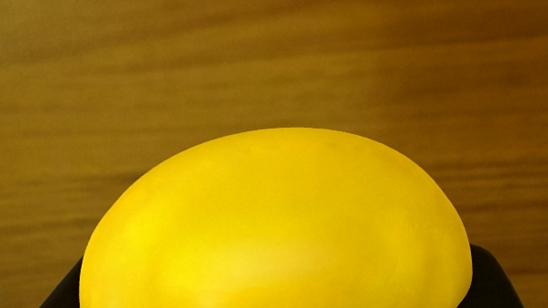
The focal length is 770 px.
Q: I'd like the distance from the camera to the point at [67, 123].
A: 16.7 cm or so.
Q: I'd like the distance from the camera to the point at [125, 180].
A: 17.9 cm or so.
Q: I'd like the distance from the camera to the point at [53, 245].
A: 19.4 cm or so.
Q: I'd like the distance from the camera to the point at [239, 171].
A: 8.4 cm or so.
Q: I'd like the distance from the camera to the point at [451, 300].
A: 9.3 cm or so.
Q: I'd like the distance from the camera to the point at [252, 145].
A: 8.8 cm or so.
